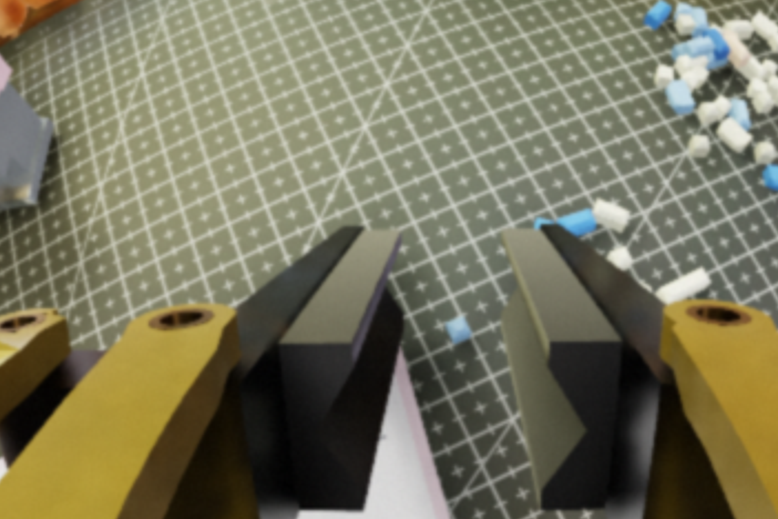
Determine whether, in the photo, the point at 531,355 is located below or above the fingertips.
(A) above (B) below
(B) below
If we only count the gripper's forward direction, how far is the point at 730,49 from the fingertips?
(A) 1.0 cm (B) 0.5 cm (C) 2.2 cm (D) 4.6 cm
(D) 4.6 cm
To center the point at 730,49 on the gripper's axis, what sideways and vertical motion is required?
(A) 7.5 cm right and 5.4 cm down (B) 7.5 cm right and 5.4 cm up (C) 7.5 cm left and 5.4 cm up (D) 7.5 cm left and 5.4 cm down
(B) 7.5 cm right and 5.4 cm up
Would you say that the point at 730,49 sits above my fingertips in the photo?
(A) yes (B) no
(A) yes
